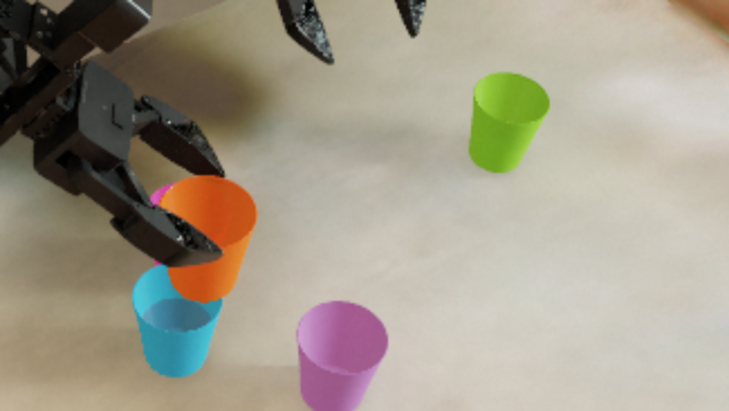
- Say the depth of the green plastic cup at (x=494, y=122). Report lengths in cm. Round it. Return JSON.
- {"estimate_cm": 127}
- Say the depth of the purple plastic cup at (x=357, y=346). Report lengths in cm. Round it. Return JSON.
- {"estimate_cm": 111}
- Say the depth of the point at (x=59, y=174). Report lengths in cm. Round it. Return JSON.
- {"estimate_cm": 88}
- Say the depth of the point at (x=59, y=169). Report lengths in cm. Round it. Return JSON.
- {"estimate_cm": 88}
- Say the depth of the point at (x=120, y=117). Report lengths in cm. Round it. Return JSON.
- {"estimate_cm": 89}
- Say the depth of the point at (x=90, y=90). Report lengths in cm. Round it. Return JSON.
- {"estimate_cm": 89}
- what is distance of the point at (x=113, y=209) to the camera
Report lengths in cm. Round it. Return JSON.
- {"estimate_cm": 89}
- Looking at this photo, what's the depth of the point at (x=1, y=126), in cm? Round it. Return JSON.
- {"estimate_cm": 87}
